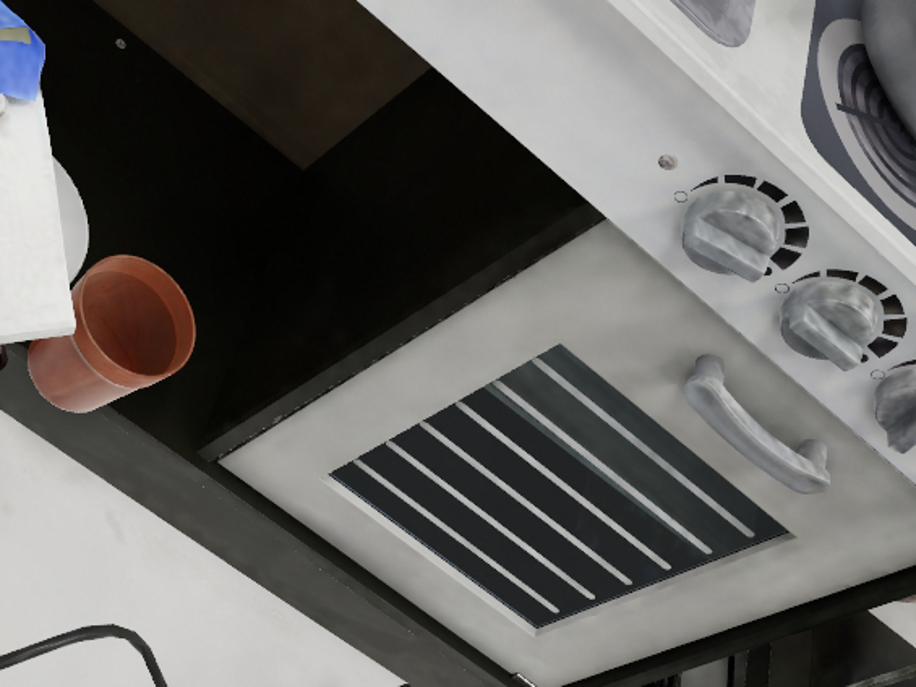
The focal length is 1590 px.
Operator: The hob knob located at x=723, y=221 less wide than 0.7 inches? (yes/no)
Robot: no
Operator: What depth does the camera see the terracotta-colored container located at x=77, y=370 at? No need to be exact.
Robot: About 35 inches.
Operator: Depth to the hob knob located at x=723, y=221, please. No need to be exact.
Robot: It's roughly 28 inches from the lens.
